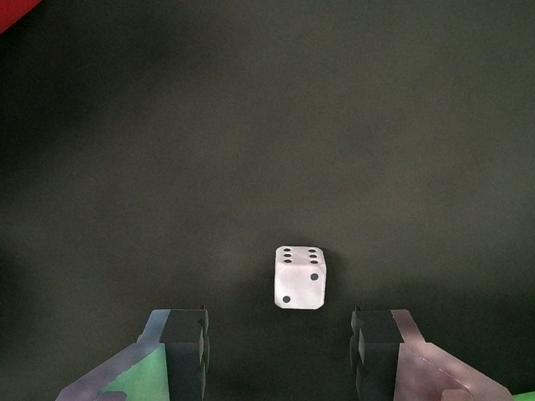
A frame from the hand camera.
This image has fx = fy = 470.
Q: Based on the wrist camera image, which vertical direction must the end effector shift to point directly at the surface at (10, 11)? up
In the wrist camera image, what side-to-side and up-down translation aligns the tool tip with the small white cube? right by 0.006 m; up by 0.008 m
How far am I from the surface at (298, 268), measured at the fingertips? 0.023 m
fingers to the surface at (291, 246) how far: 0.036 m
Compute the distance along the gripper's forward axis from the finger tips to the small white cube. 0.019 m
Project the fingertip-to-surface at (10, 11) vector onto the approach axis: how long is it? 0.026 m
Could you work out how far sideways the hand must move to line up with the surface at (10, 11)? left by 0.074 m
